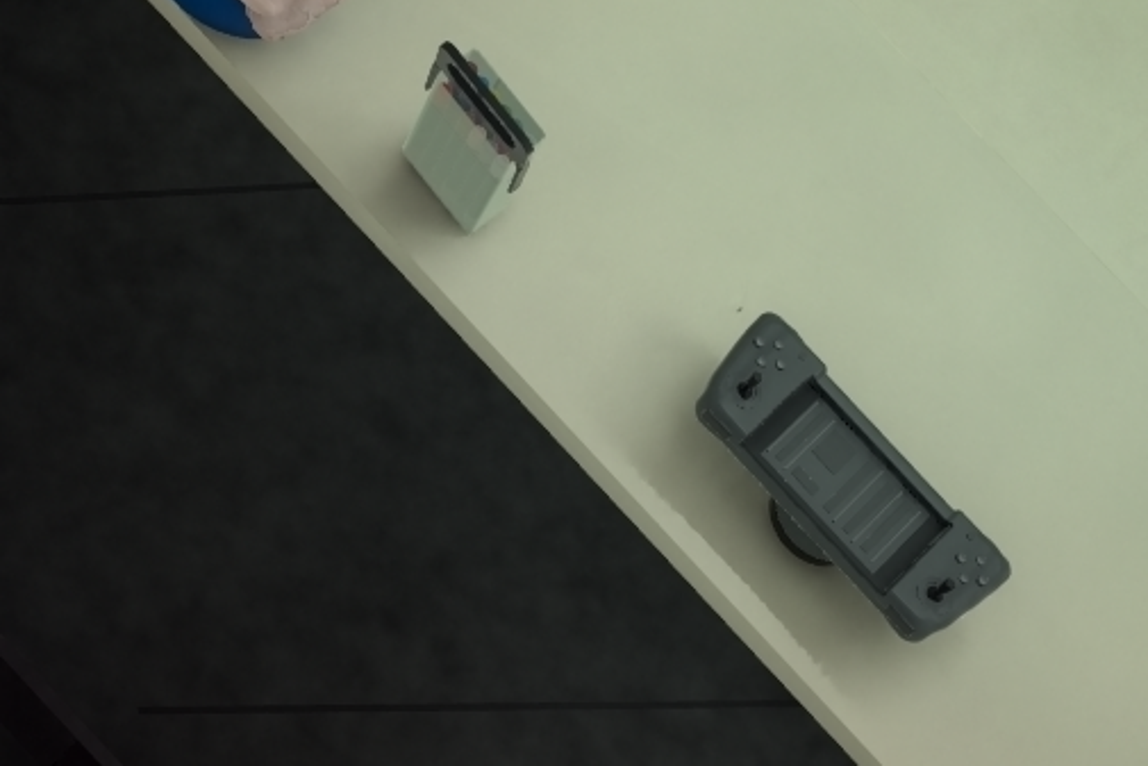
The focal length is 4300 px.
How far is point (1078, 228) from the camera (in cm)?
276.6
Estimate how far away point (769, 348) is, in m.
2.538
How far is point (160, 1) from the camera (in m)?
2.541
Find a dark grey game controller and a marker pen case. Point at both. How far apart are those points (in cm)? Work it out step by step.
Dark grey game controller: pixel (946, 562), depth ≈ 252.7 cm
Marker pen case: pixel (473, 162), depth ≈ 245.7 cm
Gap in the image plane ≈ 36.0 cm
Depth gap = 252.7 - 245.7 = 7.0 cm
Straight-line distance = √(gap in the image plane² + depth gap²) = √(36.0² + 7.0²) = 36.7 cm
